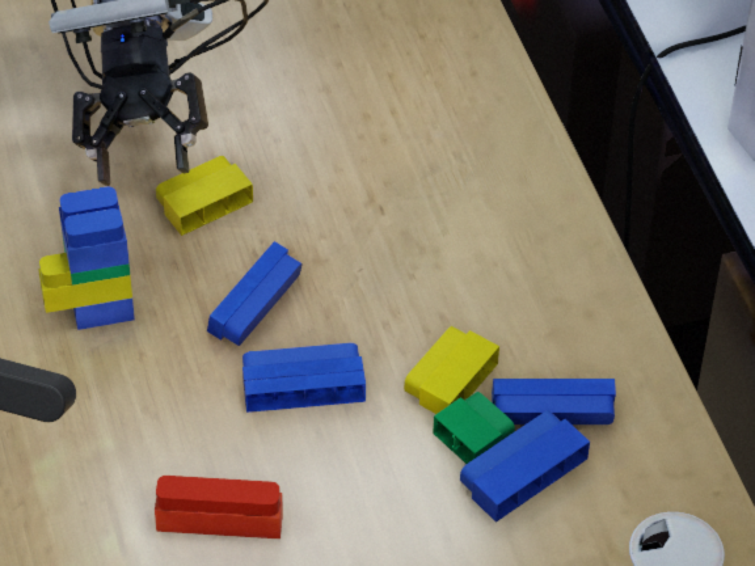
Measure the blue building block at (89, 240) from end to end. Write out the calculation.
Real size ≈ 6.4 cm
Opposite edges: (65, 245), (125, 235)
Size in pixels = √((125 - 65)² + (245 - 235)²) = 61 px
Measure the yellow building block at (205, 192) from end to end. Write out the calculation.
Real size ≈ 10.1 cm
Opposite edges: (164, 212), (245, 174)
Size in pixels = √((245 - 164)² + (212 - 174)²) = 89 px
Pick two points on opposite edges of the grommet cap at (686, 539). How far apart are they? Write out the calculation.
Real size ≈ 8.4 cm
Opposite edges: (633, 539), (717, 539)
Size in pixels = 717 - 633 = 84 px
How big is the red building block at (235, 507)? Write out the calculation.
Real size ≈ 12.7 cm
Opposite edges: (156, 503), (282, 510)
Size in pixels = √((282 - 156)² + (510 - 503)²) = 126 px
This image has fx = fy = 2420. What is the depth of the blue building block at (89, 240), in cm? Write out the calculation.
Depth = focal length · real size / size in pixels = 2420 · 6.4 / 61 = 253.9 cm
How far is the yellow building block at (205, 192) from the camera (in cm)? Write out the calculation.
Depth = focal length · real size / size in pixels = 2420 · 10.1 / 89 = 274.6 cm
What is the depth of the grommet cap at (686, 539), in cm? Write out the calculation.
Depth = focal length · real size / size in pixels = 2420 · 8.4 / 84 = 242.0 cm
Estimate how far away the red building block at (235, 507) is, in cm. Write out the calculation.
Depth = focal length · real size / size in pixels = 2420 · 12.7 / 126 = 243.9 cm
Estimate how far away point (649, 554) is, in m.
2.416
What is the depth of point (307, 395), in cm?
254.9
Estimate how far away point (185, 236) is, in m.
2.706
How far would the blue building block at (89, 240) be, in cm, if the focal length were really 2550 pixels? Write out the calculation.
Depth = focal length · real size / size in pixels = 2550 · 6.4 / 61 = 267.5 cm
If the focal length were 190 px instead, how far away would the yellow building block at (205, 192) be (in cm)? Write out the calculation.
Depth = focal length · real size / size in pixels = 190 · 10.1 / 89 = 21.6 cm
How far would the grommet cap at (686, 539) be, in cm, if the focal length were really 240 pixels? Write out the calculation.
Depth = focal length · real size / size in pixels = 240 · 8.4 / 84 = 24.0 cm
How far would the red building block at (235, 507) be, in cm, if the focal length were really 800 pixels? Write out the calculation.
Depth = focal length · real size / size in pixels = 800 · 12.7 / 126 = 80.6 cm
